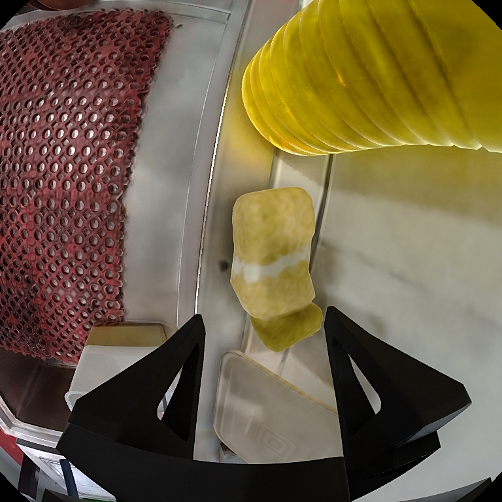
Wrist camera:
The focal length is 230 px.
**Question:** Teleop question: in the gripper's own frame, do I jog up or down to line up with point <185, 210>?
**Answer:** You'd move down.

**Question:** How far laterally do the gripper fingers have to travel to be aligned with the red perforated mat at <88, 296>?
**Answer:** That's 24.5cm left.

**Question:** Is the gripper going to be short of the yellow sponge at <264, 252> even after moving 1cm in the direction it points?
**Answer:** yes

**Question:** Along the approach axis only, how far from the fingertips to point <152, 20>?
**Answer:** 24.3cm or so.

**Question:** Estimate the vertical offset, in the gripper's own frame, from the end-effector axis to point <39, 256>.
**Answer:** It's 3.4cm down in the gripper's frame.

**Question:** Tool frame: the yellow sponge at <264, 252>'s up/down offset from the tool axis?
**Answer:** Nudge it 2.5cm up.

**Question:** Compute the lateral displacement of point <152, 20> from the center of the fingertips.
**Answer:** Roughly 15.2cm left for point <152, 20>.

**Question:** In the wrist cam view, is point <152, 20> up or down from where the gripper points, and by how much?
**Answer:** 28.3cm up relative to the gripper axis.

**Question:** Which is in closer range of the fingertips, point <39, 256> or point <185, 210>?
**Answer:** Pretty sure it's point <185, 210>.

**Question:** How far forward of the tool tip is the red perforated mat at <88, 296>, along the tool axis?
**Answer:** I'd say 12.2cm.

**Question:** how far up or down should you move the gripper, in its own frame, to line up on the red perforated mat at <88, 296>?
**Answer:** Go 10.5cm down.

